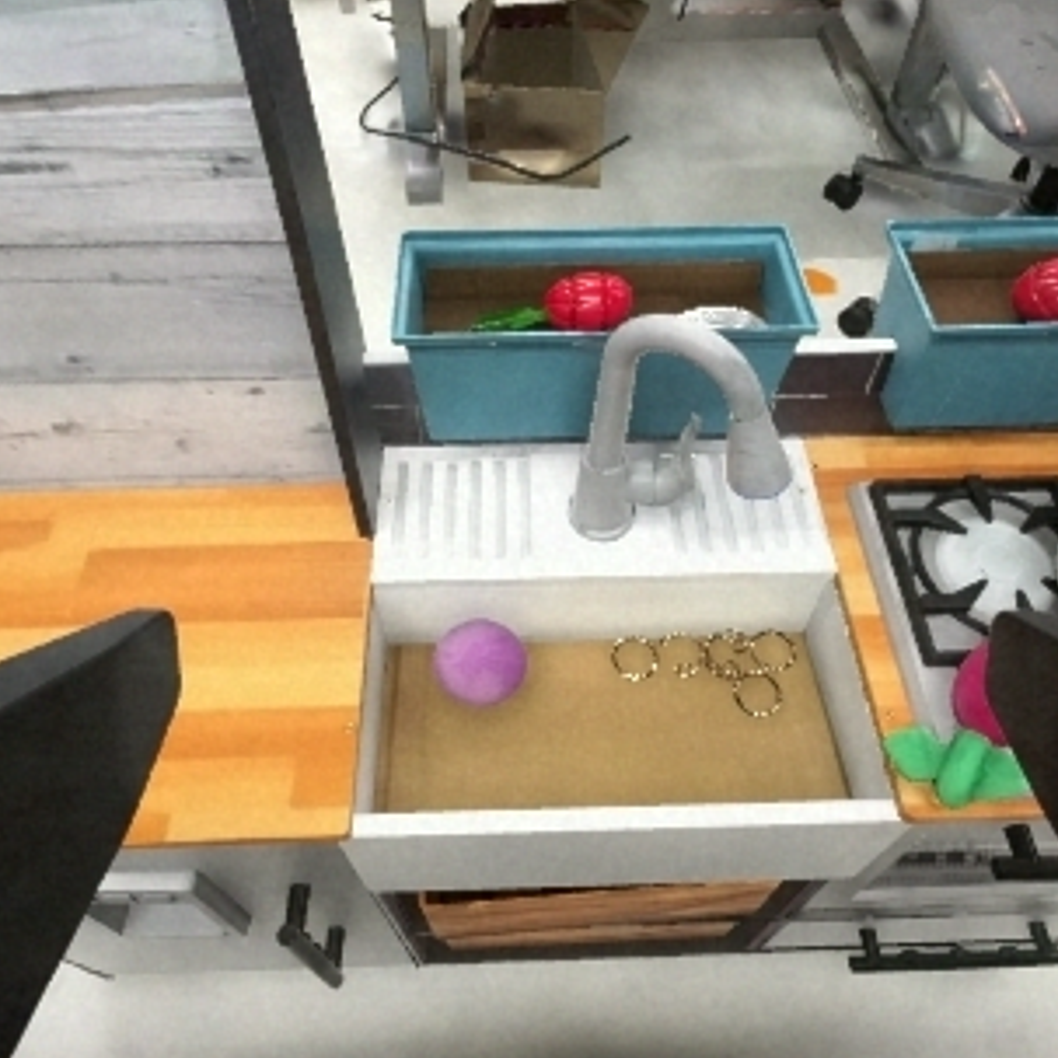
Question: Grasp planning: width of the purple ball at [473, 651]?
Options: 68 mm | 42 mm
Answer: 68 mm

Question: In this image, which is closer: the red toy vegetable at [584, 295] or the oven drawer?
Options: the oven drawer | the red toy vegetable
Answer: the red toy vegetable

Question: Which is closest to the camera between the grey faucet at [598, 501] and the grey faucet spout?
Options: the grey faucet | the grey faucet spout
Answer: the grey faucet spout

